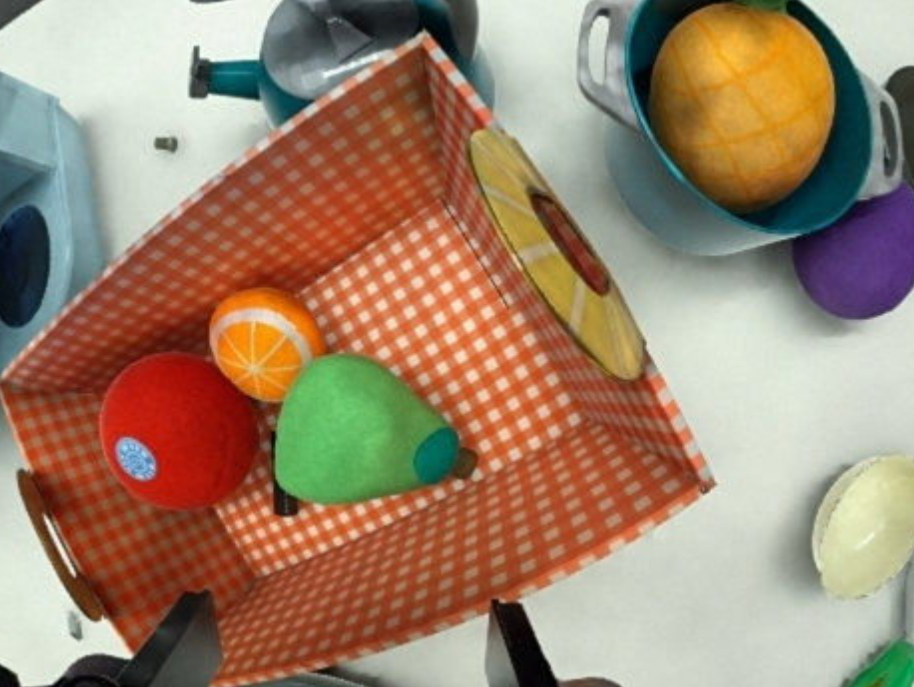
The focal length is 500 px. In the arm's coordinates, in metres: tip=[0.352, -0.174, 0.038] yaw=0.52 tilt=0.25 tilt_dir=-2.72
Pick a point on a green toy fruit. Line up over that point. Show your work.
Green toy fruit: pixel (336, 434)
Where the gripper would land: (435, 483)
Error right in the image: about -0.032 m
Error up in the image: about 0.029 m
Image right, in the arm's axes = (cos(yaw), sin(yaw)) = (cos(0.52), sin(0.52)) = (0.868, 0.497)
Image up, in the arm's axes = (-sin(yaw), cos(yaw)) = (-0.497, 0.868)
Move = error right * image right + error up * image up = -0.032 * (0.868, 0.497) + 0.029 * (-0.497, 0.868) = (-0.042, 0.009) m
Goal = tip + move = (0.352, -0.174) + (-0.042, 0.009) = (0.310, -0.165) m
Distance to move = sqrt((-0.042)^2 + 0.009^2) = 0.043 m
Lined up before moving (within 0.02 m)? 0.043 >= 0.02, so no
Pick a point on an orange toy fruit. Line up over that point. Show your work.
Orange toy fruit: pixel (262, 356)
Where the gripper would land: (435, 483)
Error right in the image: about -0.074 m
Error up in the image: about 0.056 m
Image right, in the arm's axes = (cos(yaw), sin(yaw)) = (cos(0.52), sin(0.52)) = (0.868, 0.497)
Image up, in the arm's axes = (-sin(yaw), cos(yaw)) = (-0.497, 0.868)
Move = error right * image right + error up * image up = -0.074 * (0.868, 0.497) + 0.056 * (-0.497, 0.868) = (-0.092, 0.012) m
Goal = tip + move = (0.352, -0.174) + (-0.092, 0.012) = (0.260, -0.162) m
Distance to move = sqrt((-0.092)^2 + 0.012^2) = 0.093 m
Lined up before moving (within 0.02 m)? 0.093 >= 0.02, so no
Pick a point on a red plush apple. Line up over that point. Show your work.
Red plush apple: pixel (164, 432)
Where the gripper would land: (435, 483)
Error right in the image: about -0.108 m
Error up in the image: about 0.023 m
Image right, in the arm's axes = (cos(yaw), sin(yaw)) = (cos(0.52), sin(0.52)) = (0.868, 0.497)
Image up, in the arm's axes = (-sin(yaw), cos(yaw)) = (-0.497, 0.868)
Move = error right * image right + error up * image up = -0.108 * (0.868, 0.497) + 0.023 * (-0.497, 0.868) = (-0.105, -0.034) m
Goal = tip + move = (0.352, -0.174) + (-0.105, -0.034) = (0.247, -0.208) m
Distance to move = sqrt((-0.105)^2 + (-0.034)^2) = 0.110 m
Lined up before moving (within 0.02 m)? 0.110 >= 0.02, so no
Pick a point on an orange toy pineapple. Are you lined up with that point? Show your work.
Orange toy pineapple: pixel (731, 128)
Where the gripper would land: (435, 483)
Error right in the image: about 0.119 m
Error up in the image: about 0.139 m
Image right, in the arm's axes = (cos(yaw), sin(yaw)) = (cos(0.52), sin(0.52)) = (0.868, 0.497)
Image up, in the arm's axes = (-sin(yaw), cos(yaw)) = (-0.497, 0.868)
Move = error right * image right + error up * image up = 0.119 * (0.868, 0.497) + 0.139 * (-0.497, 0.868) = (0.034, 0.180) m
Goal = tip + move = (0.352, -0.174) + (0.034, 0.180) = (0.386, 0.006) m
Distance to move = sqrt(0.034^2 + 0.180^2) = 0.183 m
Lined up (within 0.02 m)? 0.183 >= 0.02, so no
